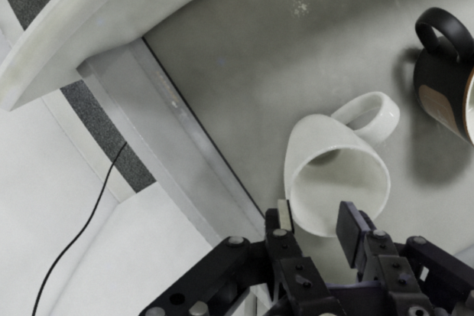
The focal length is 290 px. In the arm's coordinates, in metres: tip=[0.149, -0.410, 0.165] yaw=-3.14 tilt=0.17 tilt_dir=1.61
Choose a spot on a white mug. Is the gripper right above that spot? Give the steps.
White mug: at (313, 174)
Where the gripper would land: (295, 143)
Error right in the image ≈ 0.016 m
Error up in the image ≈ -0.023 m
Image right, in the arm's axes = (cos(yaw), sin(yaw)) = (cos(-3.14), sin(-3.14)) = (-1.000, -0.002)
Image up, in the arm's axes = (-sin(yaw), cos(yaw)) = (0.002, -1.000)
Move = error right × image right + error up × image up = 0.016 × (-1.000, -0.002) + (-0.023) × (0.002, -1.000) = (-0.016, 0.023) m
Target = tip + move = (0.149, -0.410) + (-0.016, 0.023) = (0.133, -0.387) m
Distance to move = √((-0.016)² + 0.023²) = 0.028 m
Lined up (within 0.02 m)? 0.028 ≥ 0.02, so no
